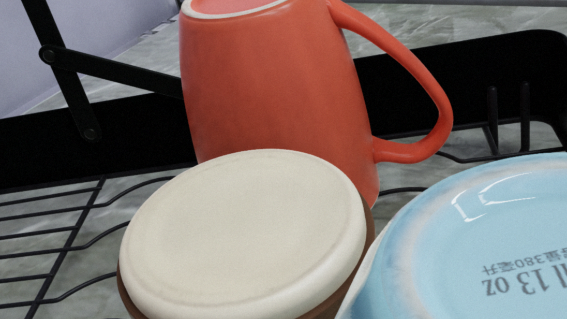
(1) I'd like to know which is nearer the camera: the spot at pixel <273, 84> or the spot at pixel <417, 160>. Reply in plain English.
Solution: I'd say the spot at pixel <273, 84>.
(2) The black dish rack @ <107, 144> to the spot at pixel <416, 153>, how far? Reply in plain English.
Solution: About 17.9 cm, straight-line.
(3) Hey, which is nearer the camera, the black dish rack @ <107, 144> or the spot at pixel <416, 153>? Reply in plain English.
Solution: The spot at pixel <416, 153> is closer to the camera.
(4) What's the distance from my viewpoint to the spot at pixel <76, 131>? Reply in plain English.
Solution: Its depth is about 35.2 cm.
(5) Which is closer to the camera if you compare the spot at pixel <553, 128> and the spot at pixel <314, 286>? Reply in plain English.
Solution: Looks like the spot at pixel <314, 286>.
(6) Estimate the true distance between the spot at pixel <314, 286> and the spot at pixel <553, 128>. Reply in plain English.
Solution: About 21.7 cm apart.
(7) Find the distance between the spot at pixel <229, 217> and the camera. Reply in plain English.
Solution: Somewhere near 15.9 cm.
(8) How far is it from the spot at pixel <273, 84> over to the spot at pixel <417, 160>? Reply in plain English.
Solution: That's roughly 8.5 cm.
